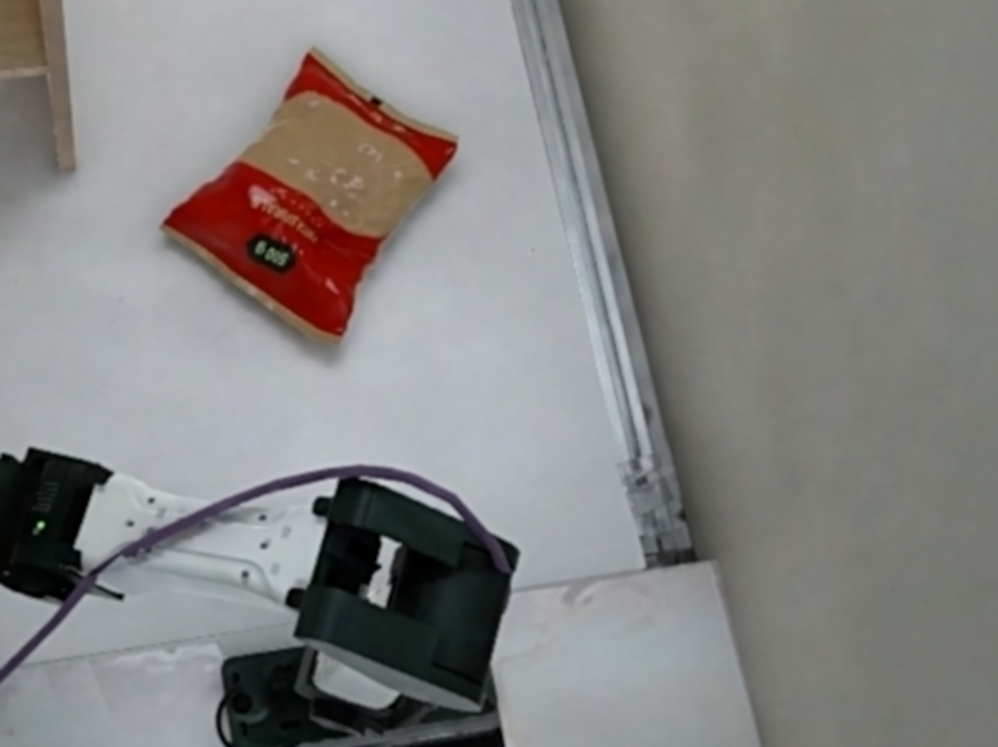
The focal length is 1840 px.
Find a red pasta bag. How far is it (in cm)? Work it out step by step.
Location: (360, 173)
Opposite edges: (245, 290), (370, 91)
Apparent size = √((370 - 245)² + (290 - 91)²) = 235 px
True size ≈ 20.1 cm
Distance from the camera = focal length × true size / apparent size = 1840 × 20.1 / 235 = 157.4 cm
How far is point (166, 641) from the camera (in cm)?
138.9
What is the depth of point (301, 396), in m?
1.466
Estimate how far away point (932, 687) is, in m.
1.075
